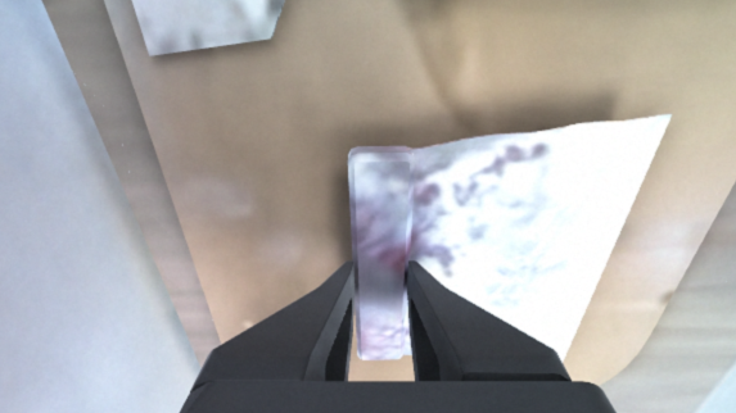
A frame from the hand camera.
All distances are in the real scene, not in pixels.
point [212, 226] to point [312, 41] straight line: 0.09 m
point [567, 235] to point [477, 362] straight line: 0.09 m
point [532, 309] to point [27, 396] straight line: 0.17 m
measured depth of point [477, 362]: 0.07 m
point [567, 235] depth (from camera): 0.13 m
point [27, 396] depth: 0.12 m
